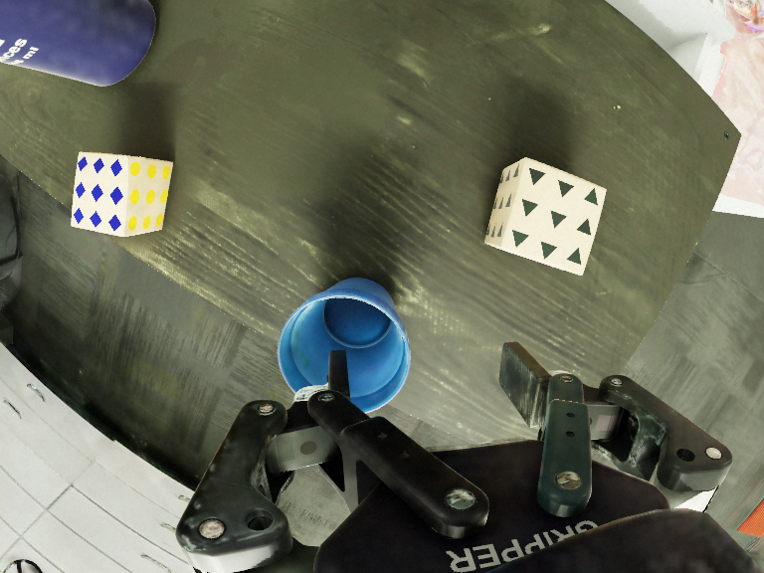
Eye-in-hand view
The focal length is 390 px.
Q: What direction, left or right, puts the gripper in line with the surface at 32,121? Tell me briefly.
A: My answer: left.
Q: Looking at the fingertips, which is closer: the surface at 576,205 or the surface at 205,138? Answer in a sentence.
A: Pretty sure it's the surface at 576,205.
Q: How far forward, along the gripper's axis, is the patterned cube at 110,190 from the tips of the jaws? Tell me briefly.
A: 0.087 metres along the approach axis.
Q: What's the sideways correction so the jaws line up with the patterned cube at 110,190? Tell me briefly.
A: Should be 0.200 metres to the left.
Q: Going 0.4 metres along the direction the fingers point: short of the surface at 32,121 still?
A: No
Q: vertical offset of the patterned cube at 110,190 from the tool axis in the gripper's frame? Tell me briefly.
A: 0.084 metres up in the tool frame.
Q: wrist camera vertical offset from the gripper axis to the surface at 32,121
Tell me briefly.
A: Around 0.173 metres up, I think.
